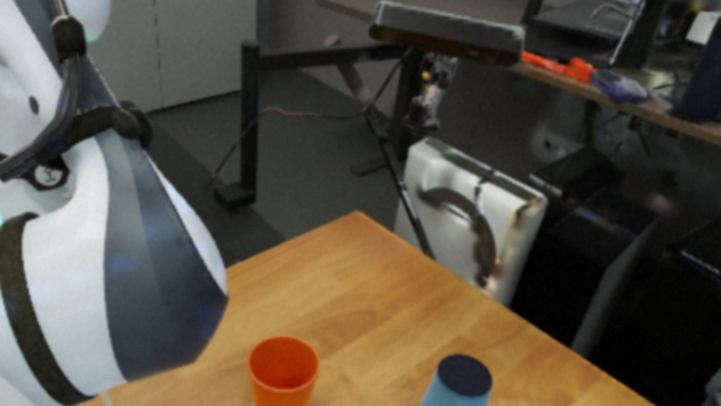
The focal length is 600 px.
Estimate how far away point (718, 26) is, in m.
1.366
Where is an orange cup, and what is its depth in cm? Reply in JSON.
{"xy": [282, 379], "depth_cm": 70.2}
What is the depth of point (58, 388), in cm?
27.9
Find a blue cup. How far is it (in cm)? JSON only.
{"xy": [462, 403], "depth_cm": 62.4}
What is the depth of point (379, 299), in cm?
85.7
